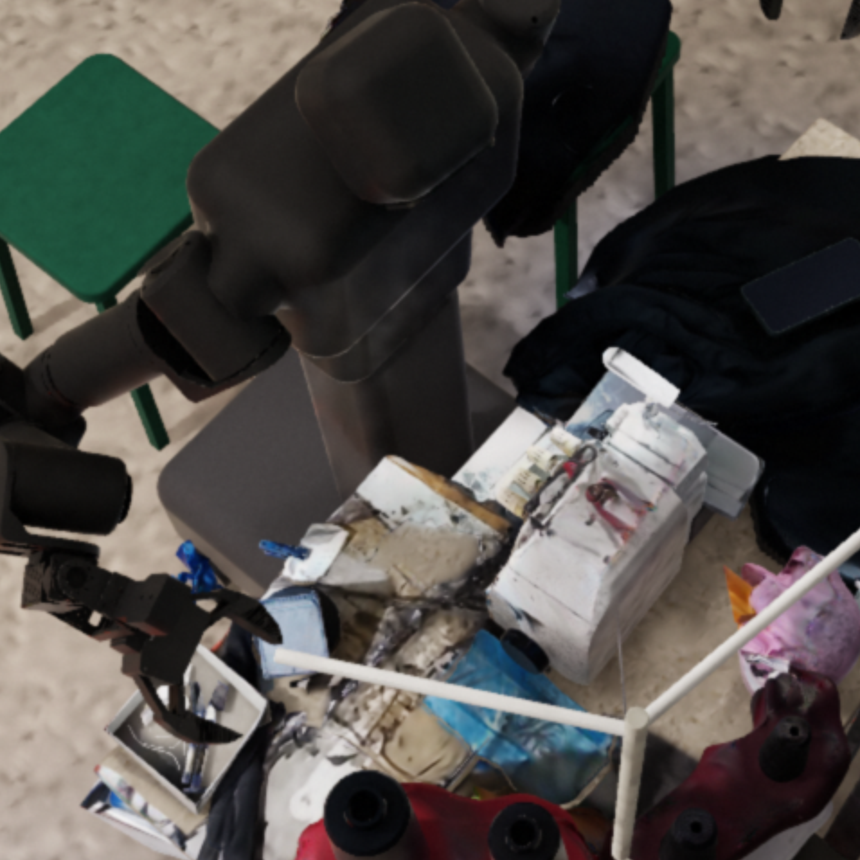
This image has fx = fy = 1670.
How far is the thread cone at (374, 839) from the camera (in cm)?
141.3
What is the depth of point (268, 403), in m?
2.569
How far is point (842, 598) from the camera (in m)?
1.672
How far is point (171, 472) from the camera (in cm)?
252.5
